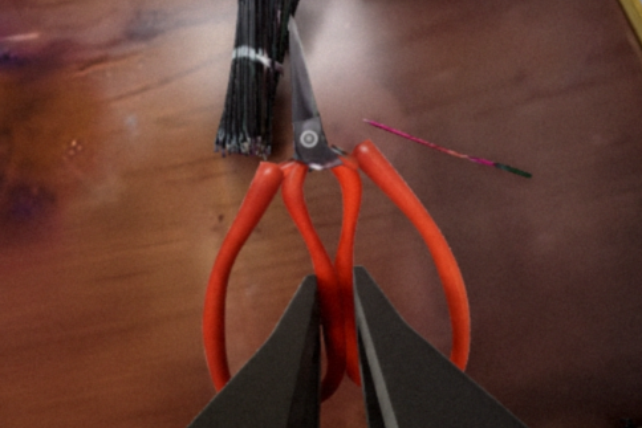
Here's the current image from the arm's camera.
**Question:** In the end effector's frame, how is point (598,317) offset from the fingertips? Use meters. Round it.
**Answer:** right: 0.13 m / down: 0.07 m / forward: 0.05 m

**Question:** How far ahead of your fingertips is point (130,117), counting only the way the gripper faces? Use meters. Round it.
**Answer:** 0.12 m

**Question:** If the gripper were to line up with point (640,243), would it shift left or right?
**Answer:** right

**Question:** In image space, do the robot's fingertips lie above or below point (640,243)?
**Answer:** below

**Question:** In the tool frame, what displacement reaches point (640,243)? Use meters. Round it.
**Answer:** right: 0.15 m / down: 0.04 m / forward: 0.07 m

